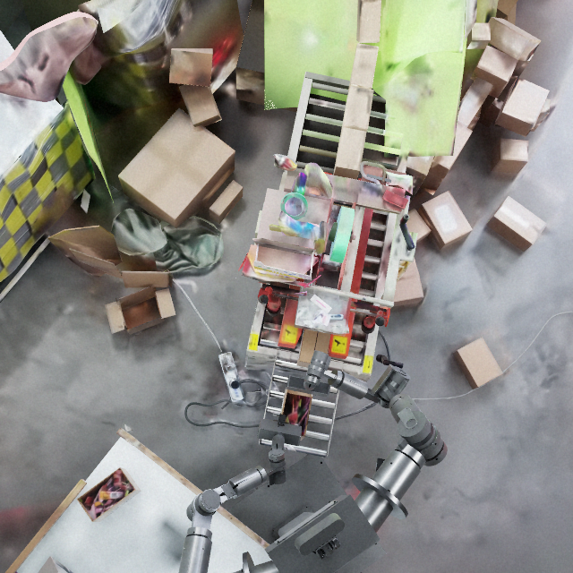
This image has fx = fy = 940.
The estimated depth of the silver roller conveyor at [323, 419] from the camera is 3.9 m.
The estimated depth of the open brown box at [149, 311] from the camera is 4.5 m.
The estimated depth of pixel [329, 346] from the camera is 3.9 m.
The estimated depth of the small brown box at [468, 360] from the camera is 4.5 m.
The estimated depth of pixel [307, 285] from the camera is 3.7 m.
The estimated depth of pixel [329, 379] from the camera is 3.5 m.
The depth of pixel [318, 115] is 4.3 m.
